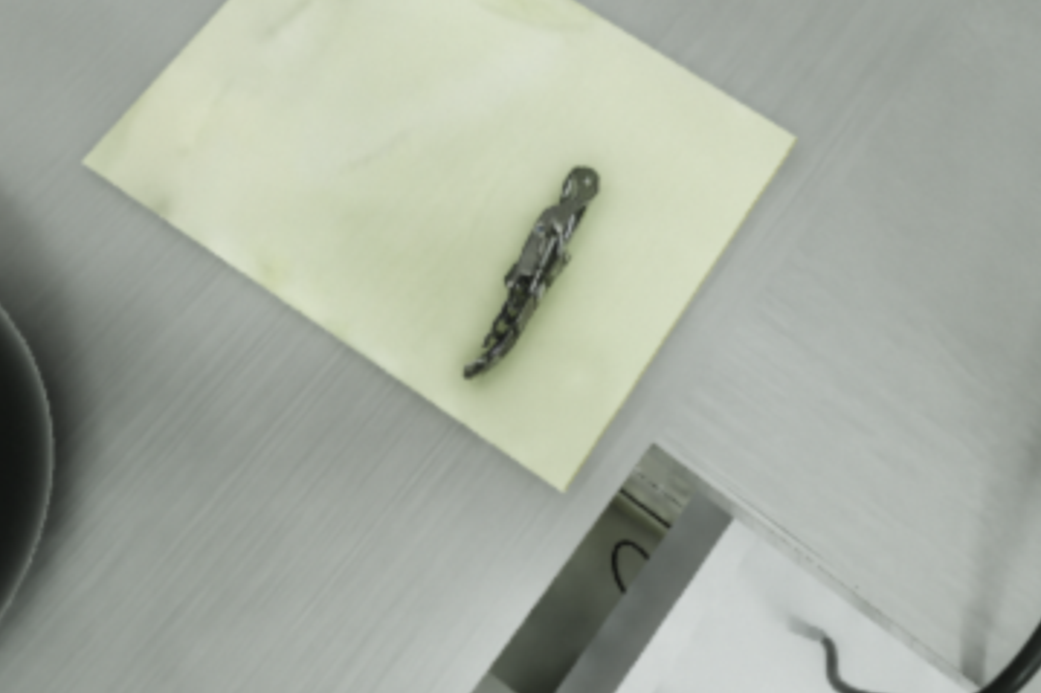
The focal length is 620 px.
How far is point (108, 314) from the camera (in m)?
0.29
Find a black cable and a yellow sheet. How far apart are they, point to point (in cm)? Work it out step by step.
Black cable: pixel (1036, 650), depth ≈ 24.2 cm
Yellow sheet: pixel (366, 143), depth ≈ 30.3 cm
Gap in the image plane ≈ 35.8 cm
Depth gap = 30.3 − 24.2 = 6.1 cm
Total distance = √(gap in the image plane² + depth gap²) = √(35.8² + 6.1²) = 36.3 cm
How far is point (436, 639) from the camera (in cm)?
26.6
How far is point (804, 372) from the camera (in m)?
0.29
